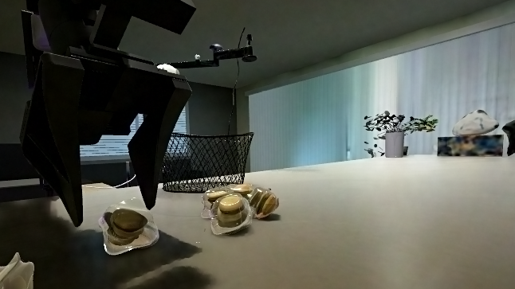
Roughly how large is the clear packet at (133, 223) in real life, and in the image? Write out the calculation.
Actual span ≈ 4.0 cm
Opposite edges: (102, 232), (152, 219)
Span in the image = √((152 - 102)² + (232 - 219)²) = 52 px
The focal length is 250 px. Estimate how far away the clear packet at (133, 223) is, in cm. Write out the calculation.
Depth = focal length · actual span / span in the image = 250 · 4.0 / 52 = 19.2 cm
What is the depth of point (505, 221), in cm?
23.6
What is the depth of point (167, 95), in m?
0.216
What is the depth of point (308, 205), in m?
0.328
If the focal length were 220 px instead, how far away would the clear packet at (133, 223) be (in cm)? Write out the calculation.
Depth = focal length · actual span / span in the image = 220 · 4.0 / 52 = 16.9 cm
